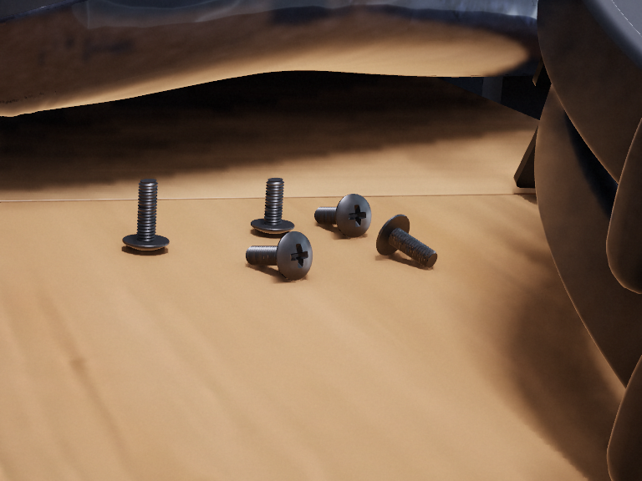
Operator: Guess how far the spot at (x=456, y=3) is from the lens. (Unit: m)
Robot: 0.656 m
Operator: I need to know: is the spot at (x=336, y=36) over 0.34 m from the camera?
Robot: yes
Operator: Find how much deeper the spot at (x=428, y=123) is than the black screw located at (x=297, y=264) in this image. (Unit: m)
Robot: 0.282 m
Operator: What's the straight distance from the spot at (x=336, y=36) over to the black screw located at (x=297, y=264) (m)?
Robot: 0.171 m
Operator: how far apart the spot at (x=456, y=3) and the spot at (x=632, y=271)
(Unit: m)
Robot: 0.363 m
